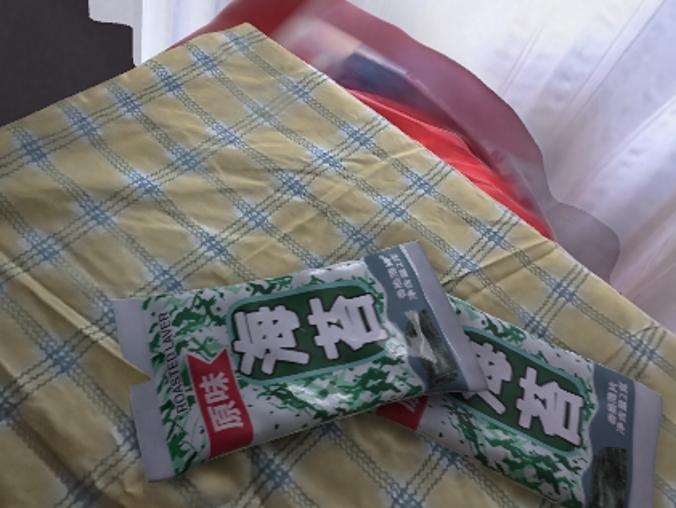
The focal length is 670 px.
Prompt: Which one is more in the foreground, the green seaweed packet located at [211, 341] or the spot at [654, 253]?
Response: the green seaweed packet located at [211, 341]

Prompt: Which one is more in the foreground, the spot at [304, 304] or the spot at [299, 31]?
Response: the spot at [304, 304]

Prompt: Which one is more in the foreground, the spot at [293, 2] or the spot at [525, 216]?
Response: the spot at [525, 216]

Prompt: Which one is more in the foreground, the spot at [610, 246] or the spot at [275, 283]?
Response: the spot at [275, 283]

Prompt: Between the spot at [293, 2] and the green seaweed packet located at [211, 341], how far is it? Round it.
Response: 19 in

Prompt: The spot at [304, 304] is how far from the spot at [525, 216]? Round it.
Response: 12 in

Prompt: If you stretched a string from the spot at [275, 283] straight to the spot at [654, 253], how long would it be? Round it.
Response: 13 in

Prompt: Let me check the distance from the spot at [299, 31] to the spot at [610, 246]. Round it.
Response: 14 in

